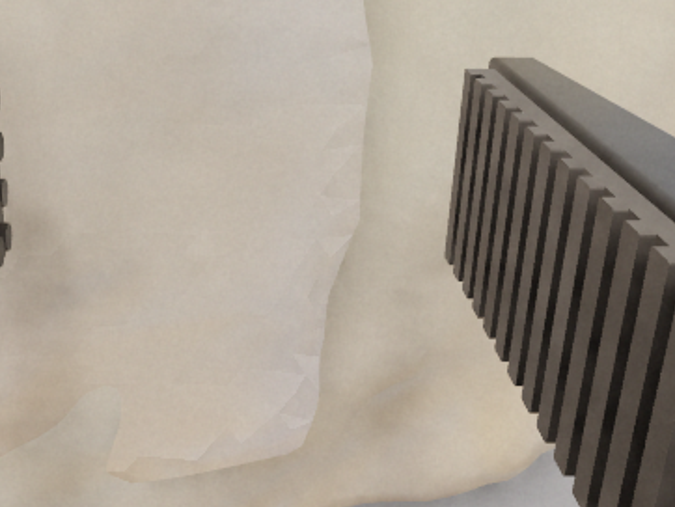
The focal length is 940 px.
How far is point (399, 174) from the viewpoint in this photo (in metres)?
0.161

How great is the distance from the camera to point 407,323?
0.175 m

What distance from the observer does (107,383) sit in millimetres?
147

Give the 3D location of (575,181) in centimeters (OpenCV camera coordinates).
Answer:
(1.7, -0.5, 7.2)

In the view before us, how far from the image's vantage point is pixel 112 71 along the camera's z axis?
12.8cm

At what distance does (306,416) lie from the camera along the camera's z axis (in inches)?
6.09

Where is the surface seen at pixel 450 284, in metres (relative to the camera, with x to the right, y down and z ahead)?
(0.021, 0.006, 0.183)

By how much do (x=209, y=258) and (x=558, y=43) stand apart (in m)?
0.077

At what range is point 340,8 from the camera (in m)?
0.131

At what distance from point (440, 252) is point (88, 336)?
0.066 m

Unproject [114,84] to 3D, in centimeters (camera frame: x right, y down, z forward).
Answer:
(-3.1, -2.4, 12.9)

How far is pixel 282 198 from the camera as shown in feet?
0.456

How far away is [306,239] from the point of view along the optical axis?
5.58 inches

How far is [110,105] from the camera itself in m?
0.130
